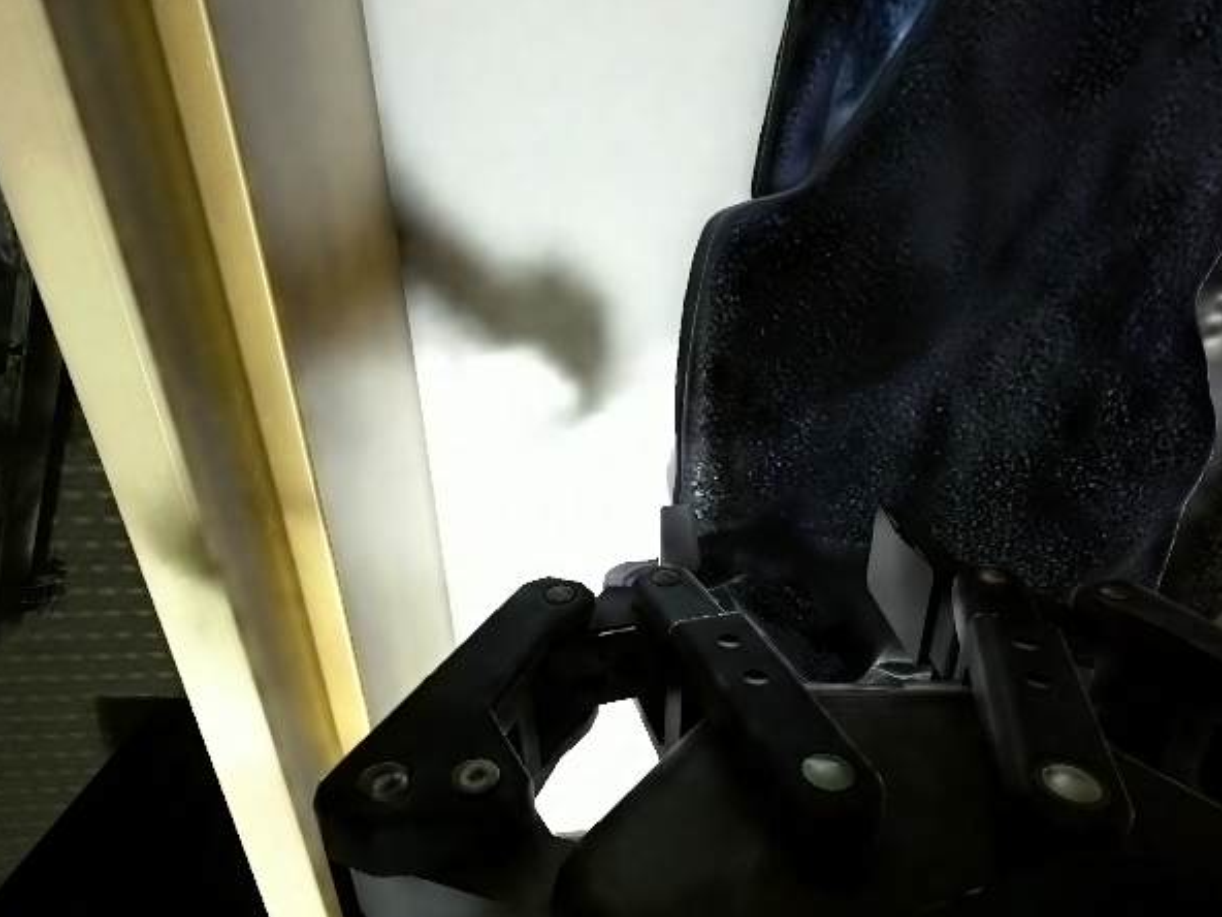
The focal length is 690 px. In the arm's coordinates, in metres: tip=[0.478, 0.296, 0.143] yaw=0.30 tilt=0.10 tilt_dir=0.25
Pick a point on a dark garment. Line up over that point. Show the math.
Dark garment: pixel (812, 48)
Going straight down, the gripper lands at: (704, 414)
Error right in the picture ≈ 0.039 m
Error up in the picture ≈ 0.125 m
Picture right, in the arm's axes = (cos(yaw), sin(yaw)) = (cos(0.30), sin(0.30)) = (0.955, 0.296)
Picture up, in the arm's axes = (-sin(yaw), cos(yaw)) = (-0.296, 0.955)
Move = error right · picture right + error up · picture up = 0.039 · (0.955, 0.296) + 0.125 · (-0.296, 0.955) = (0.000, 0.131) m
New position = tip + move = (0.478, 0.296) + (0.000, 0.131) = (0.478, 0.427) m
Length of the move = √(0.000² + 0.131²) = 0.131 m
Lined up before moving (within 0.02 m)? 0.131 ≥ 0.02, so no
